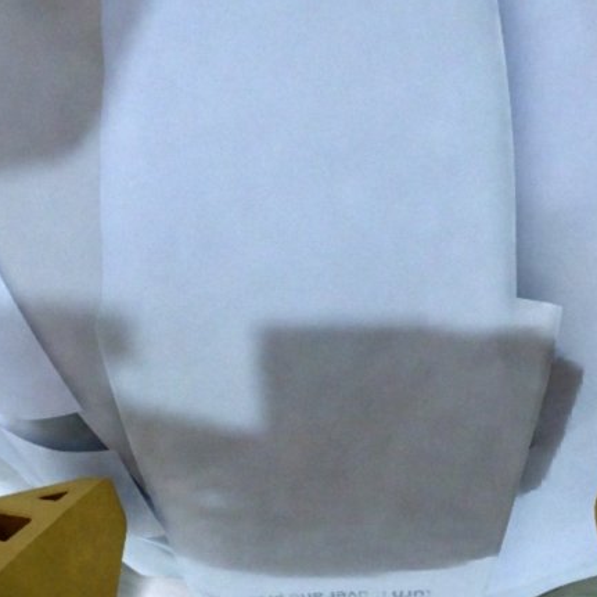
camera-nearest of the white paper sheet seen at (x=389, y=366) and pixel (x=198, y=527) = the white paper sheet seen at (x=389, y=366)
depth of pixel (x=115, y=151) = 6.5cm
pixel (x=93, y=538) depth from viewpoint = 8.4cm
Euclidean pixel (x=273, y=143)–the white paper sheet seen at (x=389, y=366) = 3.5cm
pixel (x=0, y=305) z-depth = 7.9cm
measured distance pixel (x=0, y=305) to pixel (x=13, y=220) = 1.7cm
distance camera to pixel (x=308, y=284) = 6.9cm
